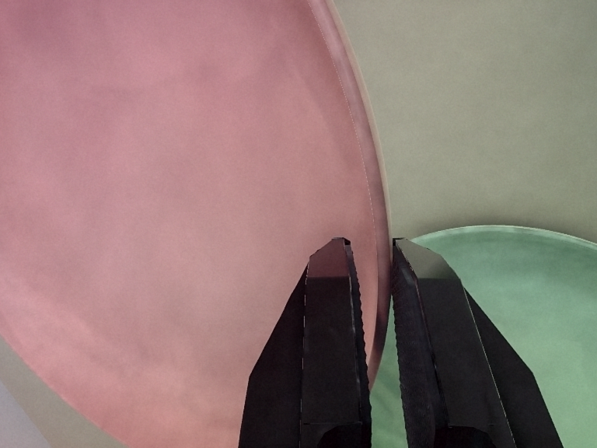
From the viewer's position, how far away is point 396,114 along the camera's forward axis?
0.756 ft

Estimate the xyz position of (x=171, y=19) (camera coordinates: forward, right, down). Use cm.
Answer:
(11.9, -2.9, -4.7)

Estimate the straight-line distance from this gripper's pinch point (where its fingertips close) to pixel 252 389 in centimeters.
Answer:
4.8

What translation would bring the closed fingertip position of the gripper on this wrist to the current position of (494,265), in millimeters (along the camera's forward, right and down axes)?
(127, 74, 14)

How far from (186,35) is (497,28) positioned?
5.18 inches

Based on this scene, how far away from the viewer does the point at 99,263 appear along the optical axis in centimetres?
18.5

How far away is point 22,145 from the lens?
0.181 meters

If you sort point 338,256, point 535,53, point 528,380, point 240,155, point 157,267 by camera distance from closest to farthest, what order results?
point 528,380 < point 338,256 < point 240,155 < point 157,267 < point 535,53

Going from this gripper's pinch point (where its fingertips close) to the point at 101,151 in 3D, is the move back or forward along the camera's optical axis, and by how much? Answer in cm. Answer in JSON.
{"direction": "forward", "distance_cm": 5.1}

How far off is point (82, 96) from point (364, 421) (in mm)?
130

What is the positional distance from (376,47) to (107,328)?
0.519 ft

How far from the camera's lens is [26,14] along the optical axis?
0.148 meters

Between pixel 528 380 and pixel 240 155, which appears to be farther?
pixel 240 155

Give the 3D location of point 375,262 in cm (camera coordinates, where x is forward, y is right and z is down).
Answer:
(10.2, 1.5, 0.8)

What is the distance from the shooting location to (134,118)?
0.464 feet

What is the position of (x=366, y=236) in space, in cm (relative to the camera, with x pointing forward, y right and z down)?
(10.5, 1.4, 0.2)

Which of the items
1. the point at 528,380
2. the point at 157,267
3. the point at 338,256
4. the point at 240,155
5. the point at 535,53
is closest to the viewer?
the point at 528,380

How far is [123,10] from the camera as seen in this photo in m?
0.127

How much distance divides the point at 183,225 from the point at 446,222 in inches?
5.46

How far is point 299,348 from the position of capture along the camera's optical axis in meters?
0.072

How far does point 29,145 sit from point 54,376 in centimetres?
8.4

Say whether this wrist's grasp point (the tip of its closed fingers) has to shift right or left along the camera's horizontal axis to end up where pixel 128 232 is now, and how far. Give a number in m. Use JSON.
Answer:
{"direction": "left", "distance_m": 0.070}

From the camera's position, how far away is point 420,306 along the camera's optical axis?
7.0 cm

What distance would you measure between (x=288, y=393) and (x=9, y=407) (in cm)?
67.0

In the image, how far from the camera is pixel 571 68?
188 mm

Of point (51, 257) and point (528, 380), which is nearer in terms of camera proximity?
point (528, 380)

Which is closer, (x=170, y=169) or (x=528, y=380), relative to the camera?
(x=528, y=380)
